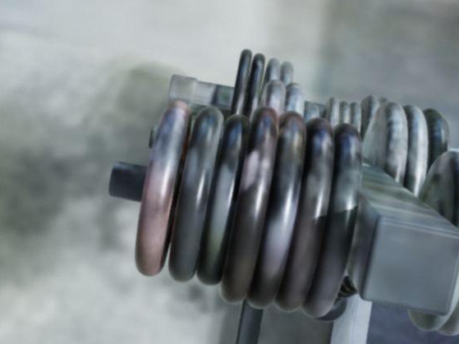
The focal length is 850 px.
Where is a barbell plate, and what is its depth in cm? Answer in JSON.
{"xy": [163, 186], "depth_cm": 52.9}
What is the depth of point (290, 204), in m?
0.518
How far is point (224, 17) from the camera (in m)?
1.726
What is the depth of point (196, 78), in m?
1.692
